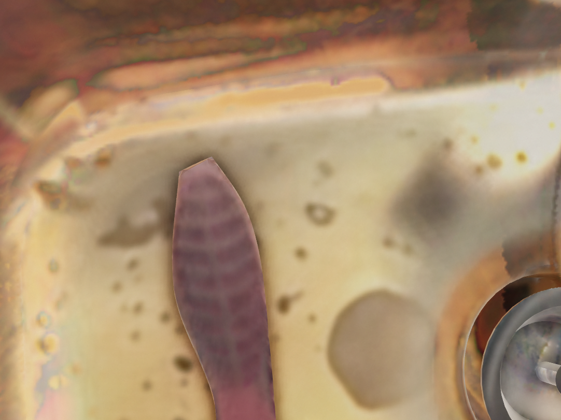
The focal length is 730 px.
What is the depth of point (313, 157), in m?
0.286
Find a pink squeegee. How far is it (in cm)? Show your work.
Position in the image: (211, 288)
Opposite edges: (181, 318), (265, 302)
Span in the image = √((265 − 181)² + (318 − 302)²) = 86 px
Physical span ≈ 3.1 cm
Depth = focal length × physical span / span in the image = 730 × 3.1 / 86 = 26.3 cm
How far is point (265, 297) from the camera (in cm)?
26.7
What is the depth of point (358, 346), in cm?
28.1
